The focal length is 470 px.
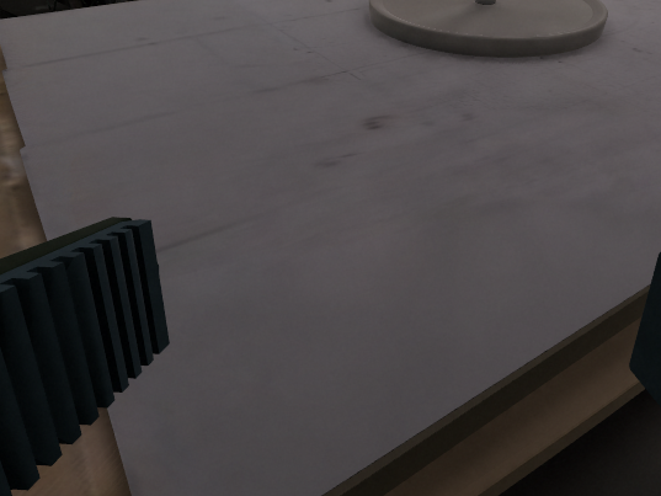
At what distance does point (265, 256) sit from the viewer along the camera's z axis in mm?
196

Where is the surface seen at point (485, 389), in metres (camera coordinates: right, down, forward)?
(0.049, 0.044, 0.140)

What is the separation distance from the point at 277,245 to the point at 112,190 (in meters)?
0.093

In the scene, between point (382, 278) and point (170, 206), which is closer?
point (382, 278)

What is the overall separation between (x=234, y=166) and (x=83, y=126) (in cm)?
10.5

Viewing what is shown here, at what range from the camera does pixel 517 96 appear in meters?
0.303

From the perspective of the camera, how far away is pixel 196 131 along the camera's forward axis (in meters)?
0.284

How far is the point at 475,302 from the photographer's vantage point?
0.169 metres

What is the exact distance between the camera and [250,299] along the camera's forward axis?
17.8 centimetres

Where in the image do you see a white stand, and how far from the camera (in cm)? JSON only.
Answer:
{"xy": [417, 14], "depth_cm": 40.7}

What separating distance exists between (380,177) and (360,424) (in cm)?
13.5

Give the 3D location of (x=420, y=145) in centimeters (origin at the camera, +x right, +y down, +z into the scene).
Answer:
(5.0, -5.6, 26.0)

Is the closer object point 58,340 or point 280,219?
point 58,340

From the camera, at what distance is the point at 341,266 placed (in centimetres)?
18.9

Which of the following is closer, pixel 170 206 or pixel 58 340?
pixel 58 340

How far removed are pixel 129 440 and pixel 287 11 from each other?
1.383ft

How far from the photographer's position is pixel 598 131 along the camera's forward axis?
0.264 meters

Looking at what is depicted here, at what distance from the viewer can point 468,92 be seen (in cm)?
31.0
